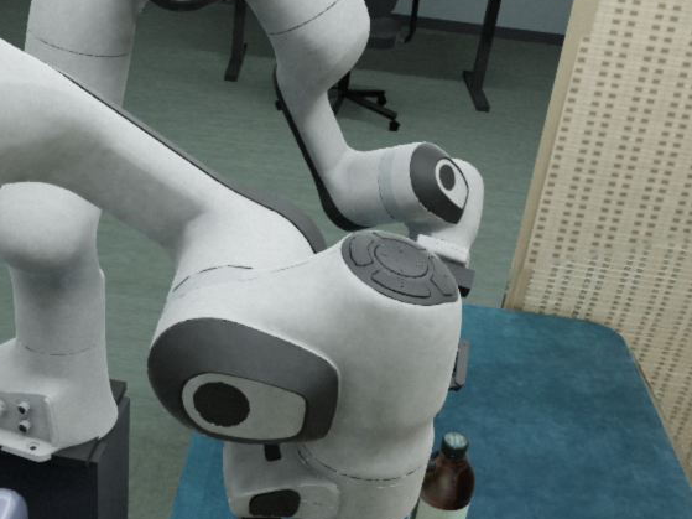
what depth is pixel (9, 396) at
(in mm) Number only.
1104
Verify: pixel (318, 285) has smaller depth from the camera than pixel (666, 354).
yep
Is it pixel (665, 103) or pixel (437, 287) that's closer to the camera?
pixel (437, 287)
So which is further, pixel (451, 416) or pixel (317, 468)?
pixel (451, 416)
